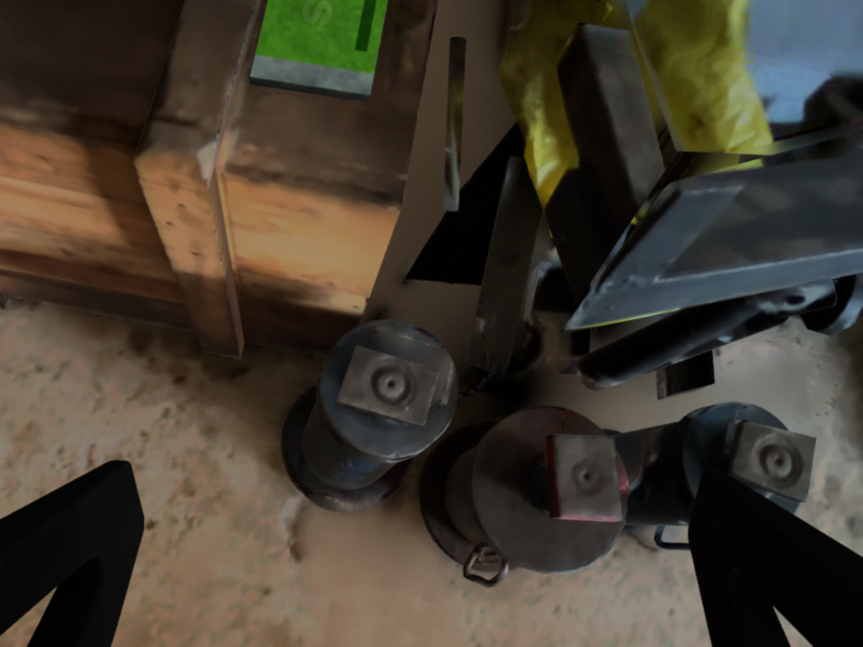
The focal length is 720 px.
[INFO] remaining stroke from the jaw tips to the point at [345, 255] (cm): 38.7
[INFO] finger-to-point at [404, 147] gap (cm): 36.3
[INFO] the point at [345, 255] L/R of the jaws: left
[INFO] distance from fingertips to the point at [388, 128] (cm): 37.1
